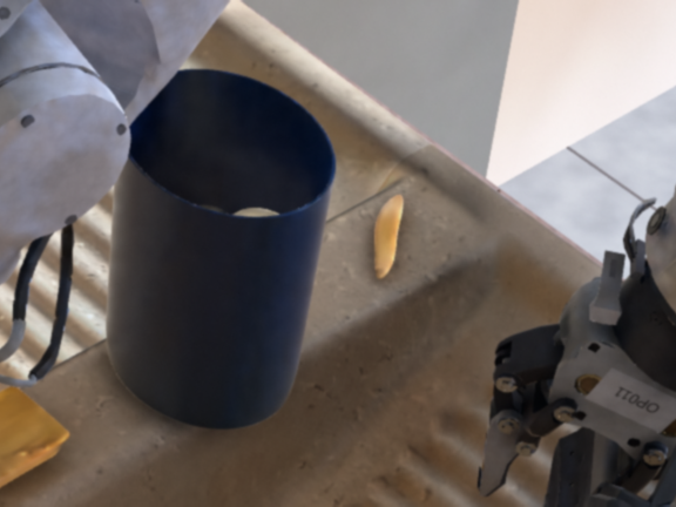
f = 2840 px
distance camera point (140, 372)
A rough figure will do.

1.4 m or so.

Work out which of the dark blue cylindrical container at (182, 355) and point (396, 15) is closer to the camera.

It looks like the dark blue cylindrical container at (182, 355) is nearer.

Find the distance between point (355, 380) and the camera. A rough figure will do.

Around 1.5 m.

Please tell me the depth of point (116, 315) as seen from the camera. A rough figure will do.

That's 1.4 m.

Does point (81, 342) sit beyond the 2 m mark from the camera? (yes/no)

No.

